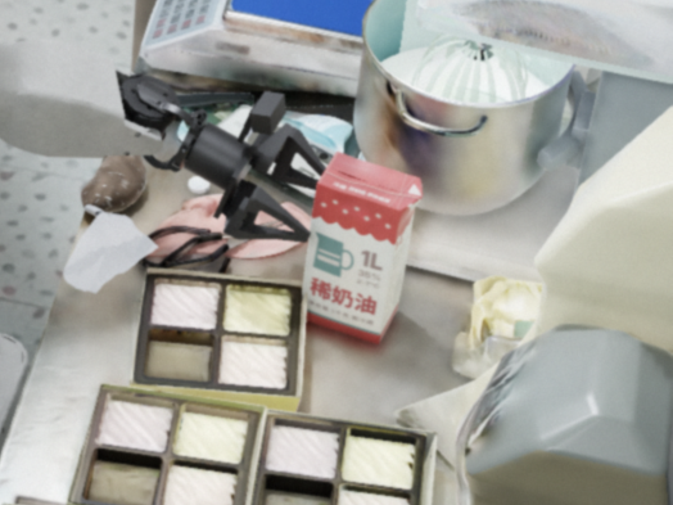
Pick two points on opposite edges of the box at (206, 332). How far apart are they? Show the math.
Physical span ≈ 17.8 cm
Endpoints: (138, 323), (304, 347)
Apparent span = sqrt((304 - 138)^2 + (347 - 323)^2) = 168 px
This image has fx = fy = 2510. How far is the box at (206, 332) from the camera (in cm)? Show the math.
Distance = focal length * physical span / apparent span = 2510 * 17.8 / 168 = 265.9 cm
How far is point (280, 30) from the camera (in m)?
2.947
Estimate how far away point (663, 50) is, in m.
2.603
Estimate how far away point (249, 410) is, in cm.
259.3
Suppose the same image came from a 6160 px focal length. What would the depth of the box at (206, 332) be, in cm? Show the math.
Distance = focal length * physical span / apparent span = 6160 * 17.8 / 168 = 652.7 cm
